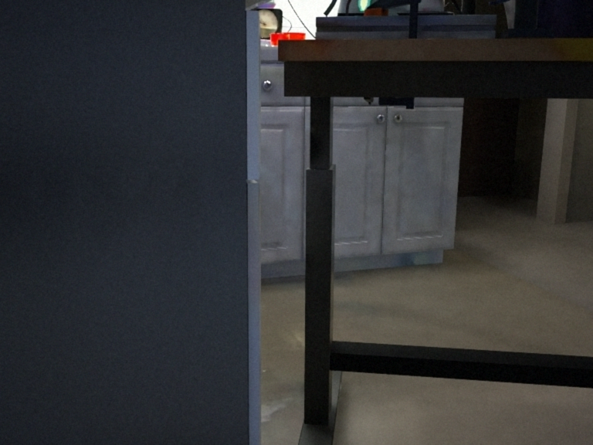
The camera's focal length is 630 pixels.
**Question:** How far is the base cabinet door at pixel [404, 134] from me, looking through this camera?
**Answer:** about 2.54 metres

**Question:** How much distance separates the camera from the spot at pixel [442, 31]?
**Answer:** about 0.95 metres

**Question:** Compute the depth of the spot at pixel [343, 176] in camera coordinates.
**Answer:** about 2.50 metres

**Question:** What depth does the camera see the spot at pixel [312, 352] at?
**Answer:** about 1.31 metres

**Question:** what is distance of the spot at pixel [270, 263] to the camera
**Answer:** about 2.48 metres

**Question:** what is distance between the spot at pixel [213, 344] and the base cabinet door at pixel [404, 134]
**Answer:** about 2.05 metres

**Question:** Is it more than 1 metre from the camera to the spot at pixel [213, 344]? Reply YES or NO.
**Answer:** NO

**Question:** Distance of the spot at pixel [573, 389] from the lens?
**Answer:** about 1.67 metres

